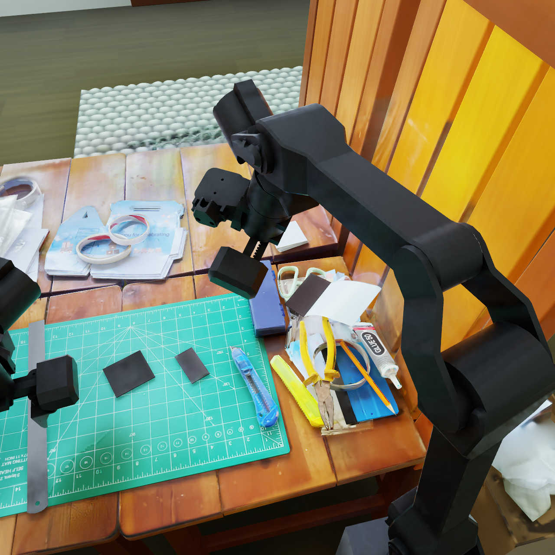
Is the ruler at 39,454 at less than 110 cm from the camera?
1: Yes 2: No
1

From the ruler at 39,454, how far is the white brown sheet at 348,298?
1: 25 cm 2: 50 cm 3: 7 cm 4: 13 cm
2

Tell which is farther away: the surface at 471,238 or the yellow handled pliers at 326,396.
1: the yellow handled pliers at 326,396 2: the surface at 471,238
1

How far into the scene is the surface at 77,429, counting from the camera?
1: 146 cm 2: 68 cm 3: 31 cm 4: 15 cm
2

Of the surface at 445,373 and the surface at 498,315, which sits deeper in the scene?
1: the surface at 445,373 2: the surface at 498,315
2

Range to the white brown sheet at 348,298?
1: 76 cm 2: 114 cm 3: 171 cm
1

